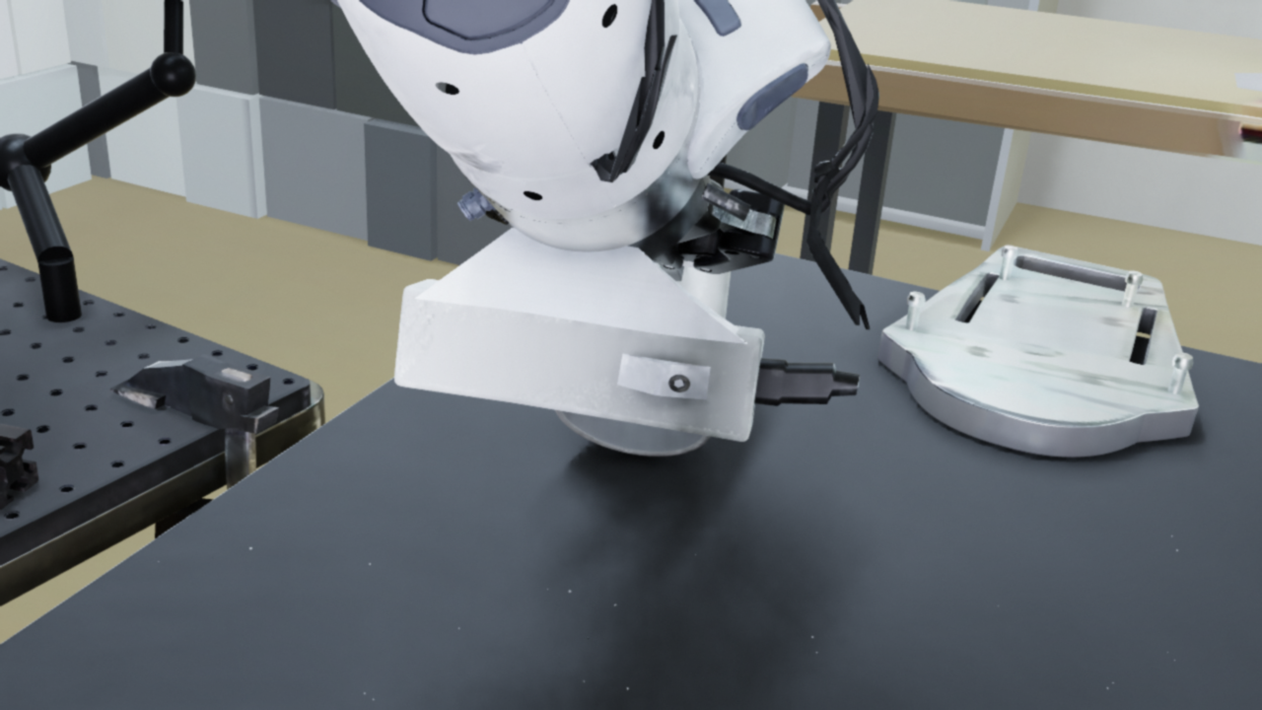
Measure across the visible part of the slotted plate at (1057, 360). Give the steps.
Actual span ~ 17.9 cm
Edge pixels: (894, 323), (1191, 384)
Span in the image = sqrt((1191 - 894)**2 + (384 - 323)**2) = 303 px
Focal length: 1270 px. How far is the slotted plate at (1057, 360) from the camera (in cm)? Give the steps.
Distance from the camera = focal length * actual span / span in the image = 1270 * 17.9 / 303 = 75.0 cm
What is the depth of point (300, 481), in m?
0.64
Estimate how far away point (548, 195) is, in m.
0.40
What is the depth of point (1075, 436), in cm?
70.6
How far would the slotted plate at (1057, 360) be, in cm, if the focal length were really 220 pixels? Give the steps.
Distance from the camera = focal length * actual span / span in the image = 220 * 17.9 / 303 = 13.0 cm
